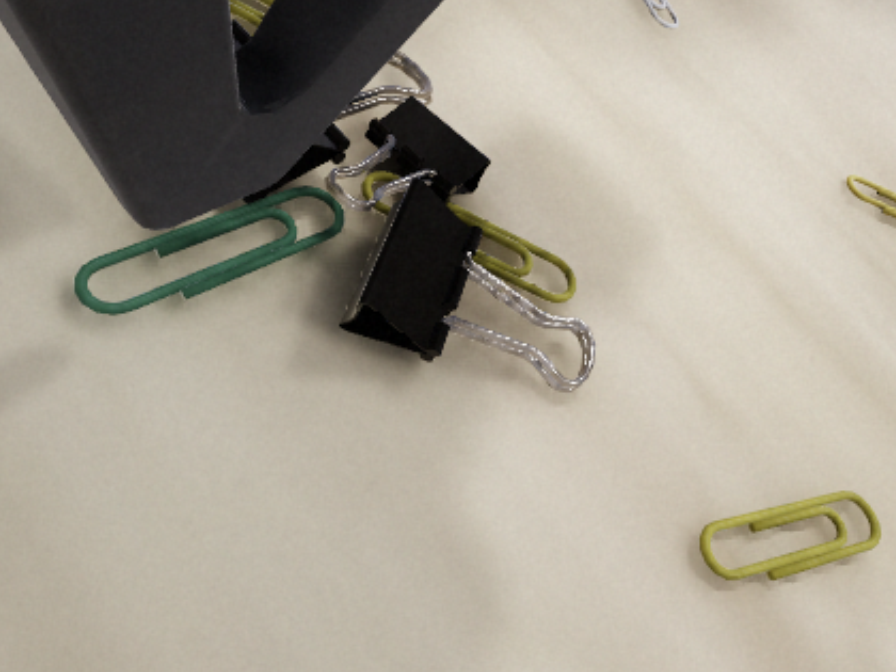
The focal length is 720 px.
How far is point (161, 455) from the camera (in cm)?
7.1
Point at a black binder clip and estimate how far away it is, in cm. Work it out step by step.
Location: (425, 286)
Edges: (371, 249), (594, 347)
Size in pixels = √((594 - 371)² + (347 - 249)²) = 244 px
Actual size ≈ 3.2 cm
Depth = focal length · actual size / size in pixels = 720 · 3.2 / 244 = 9.4 cm
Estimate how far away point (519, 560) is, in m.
0.080
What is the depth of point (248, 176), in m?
0.062
